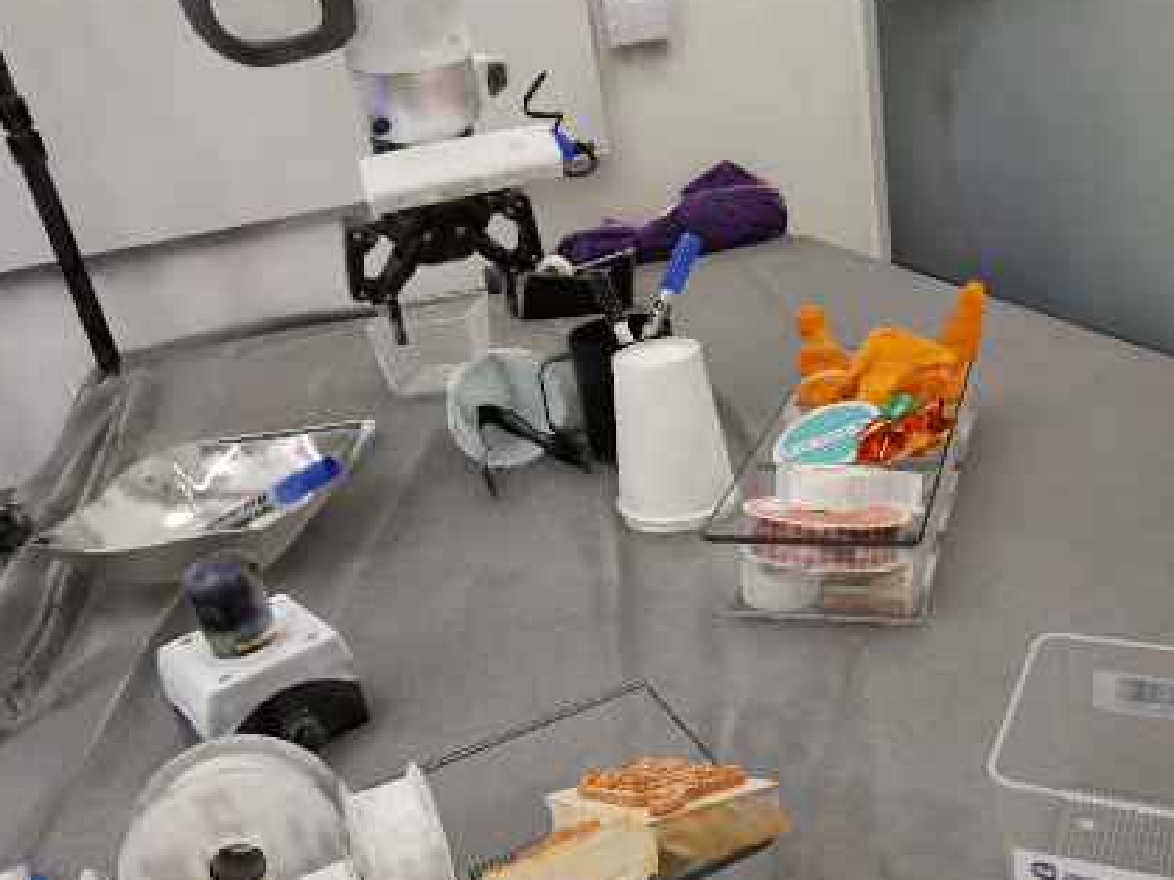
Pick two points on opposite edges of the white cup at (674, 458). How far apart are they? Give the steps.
True size ≈ 13.4 cm
Opposite edges: (671, 339), (676, 531)
Size in the image = sqrt((676 - 671)^2 + (531 - 339)^2) = 192 px
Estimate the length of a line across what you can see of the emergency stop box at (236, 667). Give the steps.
True size ≈ 9.4 cm
Opposite edges: (165, 703), (325, 623)
Size in the image = sqrt((325 - 165)^2 + (703 - 623)^2) = 179 px
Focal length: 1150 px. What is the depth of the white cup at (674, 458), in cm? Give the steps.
Depth = focal length * true size / size in the image = 1150 * 13.4 / 192 = 80.3 cm
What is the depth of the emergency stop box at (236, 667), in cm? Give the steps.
Depth = focal length * true size / size in the image = 1150 * 9.4 / 179 = 60.4 cm
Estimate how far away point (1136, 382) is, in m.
0.92
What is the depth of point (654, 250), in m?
1.52
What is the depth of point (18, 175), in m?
1.31
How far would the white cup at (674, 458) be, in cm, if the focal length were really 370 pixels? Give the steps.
Depth = focal length * true size / size in the image = 370 * 13.4 / 192 = 25.8 cm
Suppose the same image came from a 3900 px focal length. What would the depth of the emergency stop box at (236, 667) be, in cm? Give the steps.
Depth = focal length * true size / size in the image = 3900 * 9.4 / 179 = 204.8 cm
